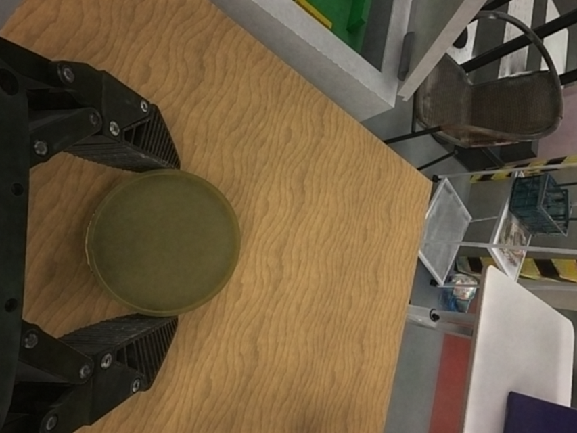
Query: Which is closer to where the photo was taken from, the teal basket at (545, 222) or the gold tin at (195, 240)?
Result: gold tin
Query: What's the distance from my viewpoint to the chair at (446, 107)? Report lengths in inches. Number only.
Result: 54.2
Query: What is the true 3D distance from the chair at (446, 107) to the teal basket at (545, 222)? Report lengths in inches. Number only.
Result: 28.5
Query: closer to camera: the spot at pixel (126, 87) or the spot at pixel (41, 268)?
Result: spot at pixel (126, 87)
